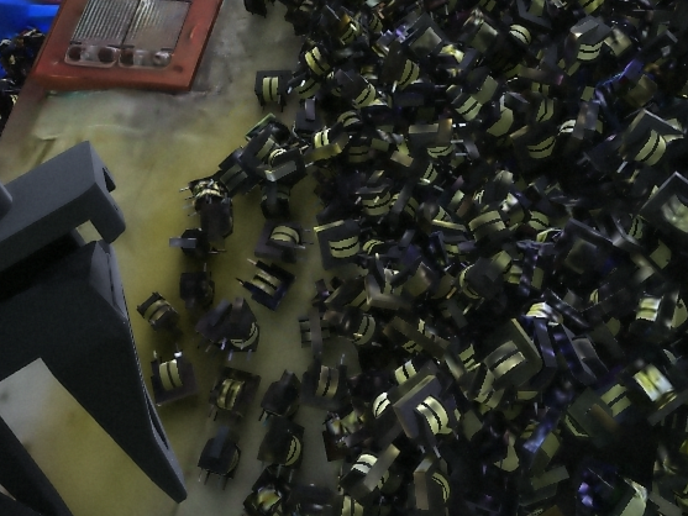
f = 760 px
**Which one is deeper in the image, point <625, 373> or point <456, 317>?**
point <456, 317>

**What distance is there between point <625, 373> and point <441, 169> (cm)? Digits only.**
9.7

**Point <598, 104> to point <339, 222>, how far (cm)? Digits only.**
9.4

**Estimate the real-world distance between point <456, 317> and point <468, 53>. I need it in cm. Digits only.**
9.5

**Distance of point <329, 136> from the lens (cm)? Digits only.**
27.4

